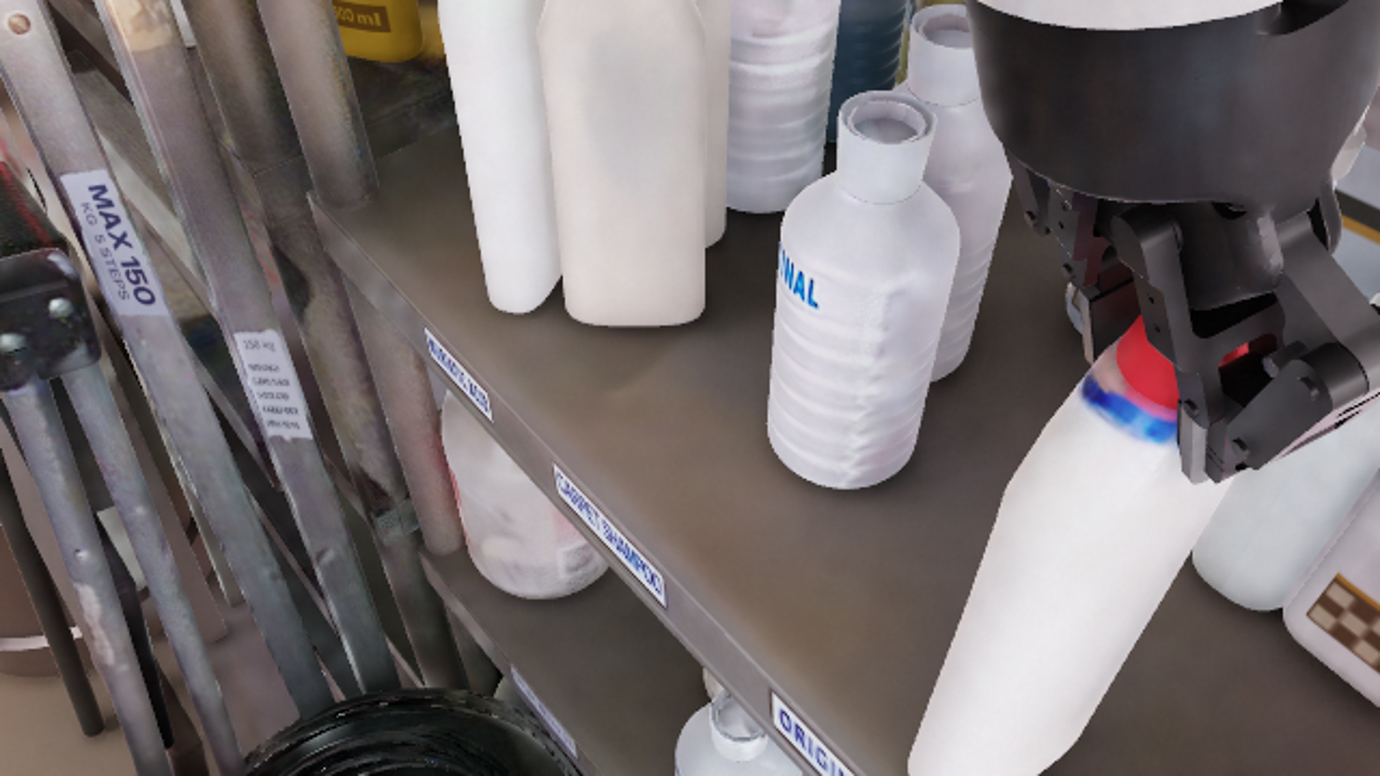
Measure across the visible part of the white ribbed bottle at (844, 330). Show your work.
Actual size: about 8.2 cm
Edge pixels: (774, 321), (937, 342)
Size in the image = sqrt((937 - 774)^2 + (342 - 321)^2) = 164 px
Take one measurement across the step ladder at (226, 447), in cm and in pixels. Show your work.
Actual size: about 63.5 cm
Edge pixels: (94, 65), (318, 713)
Size in the image = sqrt((318 - 94)^2 + (713 - 65)^2) = 686 px
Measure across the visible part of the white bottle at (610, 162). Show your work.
Actual size: about 8.5 cm
Edge pixels: (552, 162), (706, 162)
Size in the image = 706 - 552 = 154 px
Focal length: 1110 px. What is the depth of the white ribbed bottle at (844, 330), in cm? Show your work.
Distance from the camera = focal length * actual size / size in the image = 1110 * 8.2 / 164 = 55.5 cm
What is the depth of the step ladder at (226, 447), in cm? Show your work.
Distance from the camera = focal length * actual size / size in the image = 1110 * 63.5 / 686 = 102.7 cm
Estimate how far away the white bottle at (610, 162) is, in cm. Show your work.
Distance from the camera = focal length * actual size / size in the image = 1110 * 8.5 / 154 = 61.3 cm
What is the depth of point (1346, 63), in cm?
18.7
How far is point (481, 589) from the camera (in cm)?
106.0
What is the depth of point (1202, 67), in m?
0.180
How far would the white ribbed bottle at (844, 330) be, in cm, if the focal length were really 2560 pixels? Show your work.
Distance from the camera = focal length * actual size / size in the image = 2560 * 8.2 / 164 = 128.0 cm
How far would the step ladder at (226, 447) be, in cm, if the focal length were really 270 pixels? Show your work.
Distance from the camera = focal length * actual size / size in the image = 270 * 63.5 / 686 = 25.0 cm
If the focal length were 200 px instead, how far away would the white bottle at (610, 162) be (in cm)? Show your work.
Distance from the camera = focal length * actual size / size in the image = 200 * 8.5 / 154 = 11.0 cm
